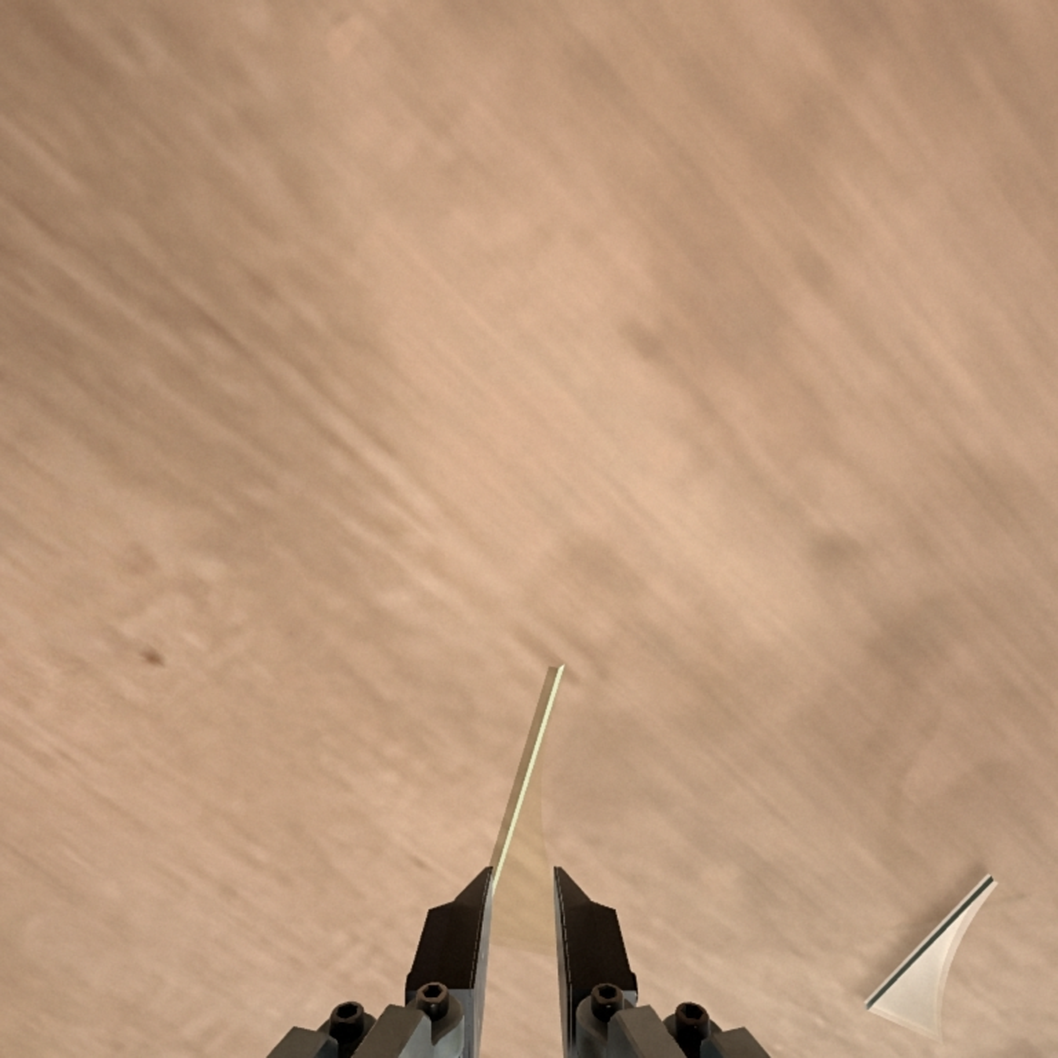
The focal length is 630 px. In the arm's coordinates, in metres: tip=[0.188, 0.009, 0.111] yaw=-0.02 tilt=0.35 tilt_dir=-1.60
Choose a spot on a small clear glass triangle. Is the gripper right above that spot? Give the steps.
Small clear glass triangle: pixel (920, 1009)
Where the gripper would land: (524, 761)
Error right in the picture ≈ 0.152 m
Error up in the picture ≈ -0.110 m
Picture right, in the arm's axes = (cos(yaw), sin(yaw)) = (cos(-0.02), sin(-0.02)) = (1.000, -0.020)
Picture up, in the arm's axes = (-sin(yaw), cos(yaw)) = (0.020, 1.000)
Move = error right * picture right + error up * picture up = 0.152 * (1.000, -0.020) + (-0.110) * (0.020, 1.000) = (0.150, -0.113) m
New position = tip + move = (0.188, 0.009) + (0.150, -0.113) = (0.338, -0.104) m
Length of the move = sqrt(0.150^2 + (-0.113)^2) = 0.188 m
Lined up (within 0.02 m)? 0.188 >= 0.02, so no
